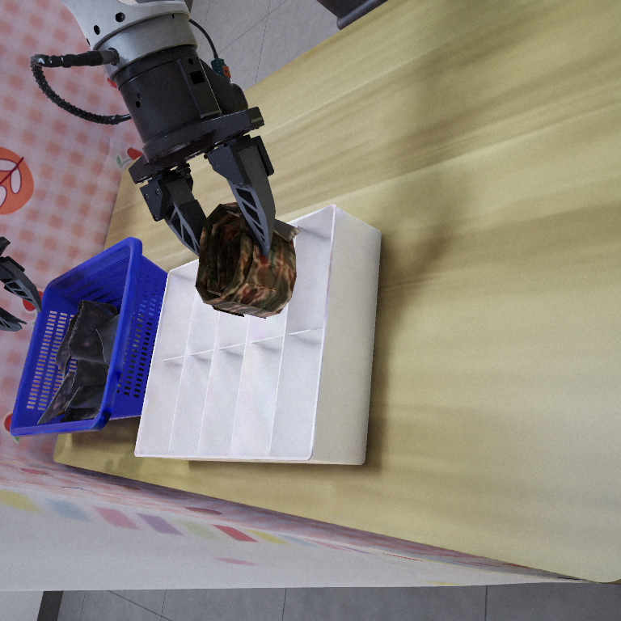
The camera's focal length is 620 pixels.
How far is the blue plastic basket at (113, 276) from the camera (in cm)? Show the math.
Real size ~ 27.2 cm
Edges: (73, 433), (108, 248)
Size in pixels = sqrt((108 - 73)**2 + (433 - 248)**2) = 188 px
Depth = focal length * real size / size in pixels = 620 * 27.2 / 188 = 89.7 cm
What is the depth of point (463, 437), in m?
0.498
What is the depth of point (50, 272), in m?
1.167
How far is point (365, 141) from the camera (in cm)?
70.4
